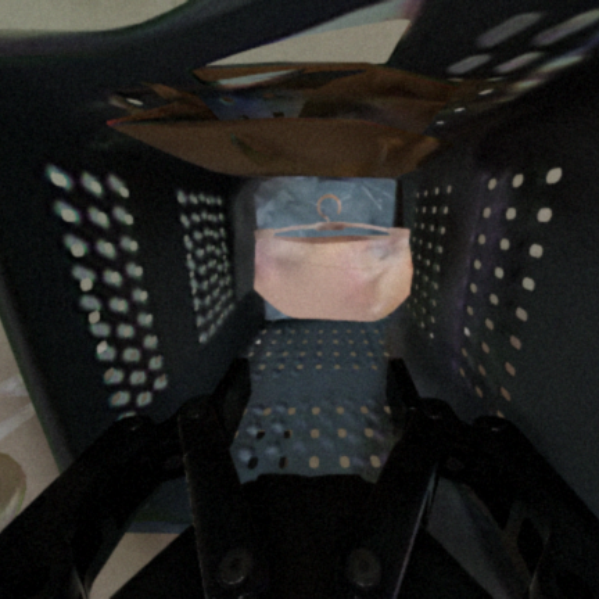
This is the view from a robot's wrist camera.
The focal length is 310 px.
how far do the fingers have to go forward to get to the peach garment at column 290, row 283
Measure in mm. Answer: 433 mm
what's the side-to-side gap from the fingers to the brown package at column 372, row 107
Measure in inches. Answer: 1.6 in right
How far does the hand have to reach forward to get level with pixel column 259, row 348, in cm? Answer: 36.4 cm
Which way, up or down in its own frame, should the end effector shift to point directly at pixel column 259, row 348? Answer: down
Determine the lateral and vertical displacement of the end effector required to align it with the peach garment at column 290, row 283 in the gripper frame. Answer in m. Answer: 0.069 m left / 0.077 m down
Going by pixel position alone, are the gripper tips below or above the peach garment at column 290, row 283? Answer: below
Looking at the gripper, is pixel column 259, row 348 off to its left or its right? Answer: left
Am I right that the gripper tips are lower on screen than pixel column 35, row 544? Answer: no
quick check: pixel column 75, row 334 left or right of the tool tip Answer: left
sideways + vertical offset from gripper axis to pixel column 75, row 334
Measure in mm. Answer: 215 mm left / 30 mm down
